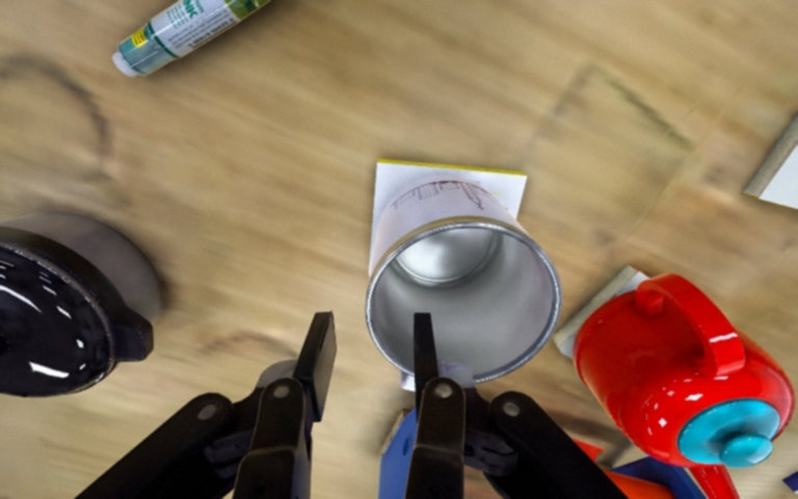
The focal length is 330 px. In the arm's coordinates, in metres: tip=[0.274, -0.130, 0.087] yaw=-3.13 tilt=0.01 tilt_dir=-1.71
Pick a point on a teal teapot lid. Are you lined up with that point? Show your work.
Teal teapot lid: at (712, 441)
Spot straight below the gripper: (383, 240)
Gap right in the image ≈ 0.198 m
Gap up in the image ≈ -0.097 m
Image right, in the arm's axes = (cos(yaw), sin(yaw)) = (cos(-3.13), sin(-3.13)) = (-1.000, -0.012)
Image up, in the arm's axes = (-sin(yaw), cos(yaw)) = (0.012, -1.000)
Move = gap right × image right + gap up × image up = 0.198 × (-1.000, -0.012) + (-0.097) × (0.012, -1.000) = (-0.199, 0.095) m
New position = tip + move = (0.274, -0.130) + (-0.199, 0.095) = (0.075, -0.035) m
Length of the move = √((-0.199)² + 0.095²) = 0.221 m
Lined up (within 0.02 m)? 0.221 ≥ 0.02, so no
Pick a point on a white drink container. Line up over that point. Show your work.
White drink container: at (458, 236)
Spot straight below the gripper: (383, 240)
Gap right in the image ≈ 0.052 m
Gap up in the image ≈ 0.001 m
Image right, in the arm's axes = (cos(yaw), sin(yaw)) = (cos(-3.13), sin(-3.13)) = (-1.000, -0.012)
Image up, in the arm's axes = (-sin(yaw), cos(yaw)) = (0.012, -1.000)
Move = gap right × image right + gap up × image up = 0.052 × (-1.000, -0.012) + 0.001 × (0.012, -1.000) = (-0.052, -0.002) m
New position = tip + move = (0.274, -0.130) + (-0.052, -0.002) = (0.222, -0.132) m
Length of the move = √((-0.052)² + (-0.002)²) = 0.052 m
Lined up before the move (within 0.02 m)? 0.052 ≥ 0.02, so no
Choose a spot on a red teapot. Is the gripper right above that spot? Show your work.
Red teapot: at (668, 375)
Spot straight below the gripper: (383, 240)
Gap right in the image ≈ 0.173 m
Gap up in the image ≈ -0.063 m
Image right, in the arm's axes = (cos(yaw), sin(yaw)) = (cos(-3.13), sin(-3.13)) = (-1.000, -0.012)
Image up, in the arm's axes = (-sin(yaw), cos(yaw)) = (0.012, -1.000)
Move = gap right × image right + gap up × image up = 0.173 × (-1.000, -0.012) + (-0.063) × (0.012, -1.000) = (-0.174, 0.061) m
New position = tip + move = (0.274, -0.130) + (-0.174, 0.061) = (0.100, -0.069) m
Length of the move = √((-0.174)² + 0.061²) = 0.184 m
Lined up (within 0.02 m)? 0.184 ≥ 0.02, so no
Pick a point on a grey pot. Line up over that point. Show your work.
Grey pot: at (126, 297)
Spot straight below the gripper: (383, 240)
Gap right in the image ≈ -0.178 m
Gap up in the image ≈ -0.037 m
Image right, in the arm's axes = (cos(yaw), sin(yaw)) = (cos(-3.13), sin(-3.13)) = (-1.000, -0.012)
Image up, in the arm's axes = (-sin(yaw), cos(yaw)) = (0.012, -1.000)
Move = gap right × image right + gap up × image up = -0.178 × (-1.000, -0.012) + (-0.037) × (0.012, -1.000) = (0.178, 0.039) m
New position = tip + move = (0.274, -0.130) + (0.178, 0.039) = (0.452, -0.091) m
Length of the move = √(0.178² + 0.039²) = 0.182 m
Lined up before the move (within 0.02 m)? 0.182 ≥ 0.02, so no
